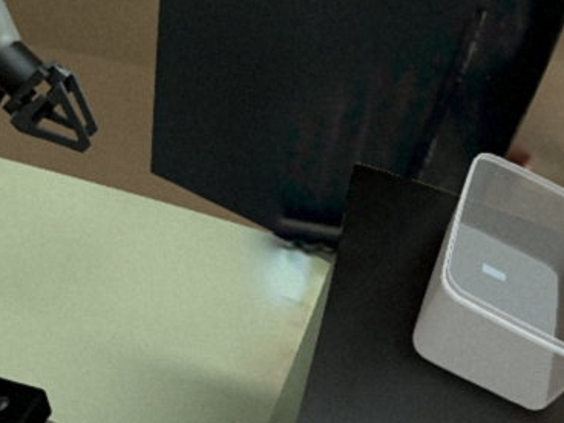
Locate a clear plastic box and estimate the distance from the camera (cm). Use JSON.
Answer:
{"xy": [531, 259], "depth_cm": 71.6}

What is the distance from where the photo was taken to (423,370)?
1.805 feet

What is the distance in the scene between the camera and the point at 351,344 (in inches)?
21.94

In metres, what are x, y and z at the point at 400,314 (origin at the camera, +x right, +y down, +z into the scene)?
(0.128, 0.107, 0.599)

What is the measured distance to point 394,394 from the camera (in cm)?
52.2

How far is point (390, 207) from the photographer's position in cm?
73.4

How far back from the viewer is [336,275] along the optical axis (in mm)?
624

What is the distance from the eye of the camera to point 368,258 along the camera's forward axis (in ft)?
2.149

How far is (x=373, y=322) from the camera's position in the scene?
0.584 m

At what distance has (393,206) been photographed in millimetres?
738
